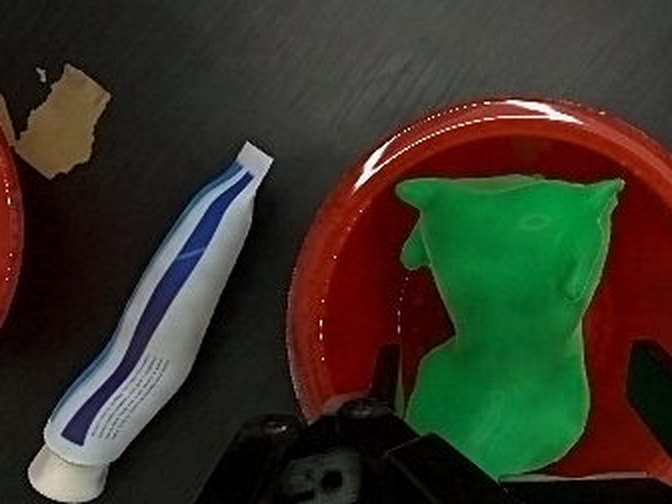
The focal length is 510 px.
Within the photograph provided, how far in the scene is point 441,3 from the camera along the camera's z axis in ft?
0.792

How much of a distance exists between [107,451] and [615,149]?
0.805 feet

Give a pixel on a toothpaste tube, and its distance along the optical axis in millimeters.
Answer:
[95,399], 230 millimeters

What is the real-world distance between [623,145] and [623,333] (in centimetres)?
8.7

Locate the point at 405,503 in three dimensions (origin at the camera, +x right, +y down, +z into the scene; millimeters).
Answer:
(13, 47, 89)

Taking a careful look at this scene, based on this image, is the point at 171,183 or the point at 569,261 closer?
the point at 569,261

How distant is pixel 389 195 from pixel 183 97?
11.9cm

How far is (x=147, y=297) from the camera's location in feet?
0.737

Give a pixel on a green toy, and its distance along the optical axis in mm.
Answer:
(483, 405), 166 mm

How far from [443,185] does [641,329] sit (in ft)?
0.386

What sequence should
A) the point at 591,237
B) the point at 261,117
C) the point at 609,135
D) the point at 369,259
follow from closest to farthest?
the point at 591,237 < the point at 609,135 < the point at 369,259 < the point at 261,117

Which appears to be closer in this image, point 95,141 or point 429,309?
point 429,309

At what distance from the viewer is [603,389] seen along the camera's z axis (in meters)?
0.208

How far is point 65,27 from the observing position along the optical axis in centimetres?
27.5

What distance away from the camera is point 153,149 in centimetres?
26.5

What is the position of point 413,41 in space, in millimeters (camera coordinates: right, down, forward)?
(39, -95, 243)

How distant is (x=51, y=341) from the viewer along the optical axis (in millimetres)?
272

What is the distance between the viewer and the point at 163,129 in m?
0.264

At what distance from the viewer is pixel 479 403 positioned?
0.167 metres
